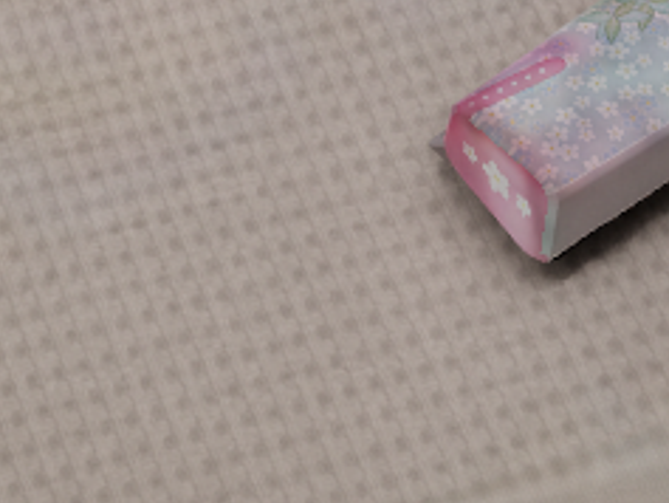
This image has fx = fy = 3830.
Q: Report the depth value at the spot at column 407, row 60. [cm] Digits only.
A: 123.2
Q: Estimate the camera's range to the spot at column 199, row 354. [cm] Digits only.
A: 116.9
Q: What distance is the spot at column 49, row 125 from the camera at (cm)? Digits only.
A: 122.3
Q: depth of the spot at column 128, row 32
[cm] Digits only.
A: 124.4
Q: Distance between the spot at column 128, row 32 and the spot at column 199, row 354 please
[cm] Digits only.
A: 12.9
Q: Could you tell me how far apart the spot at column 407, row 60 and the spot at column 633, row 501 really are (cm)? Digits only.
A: 18.1
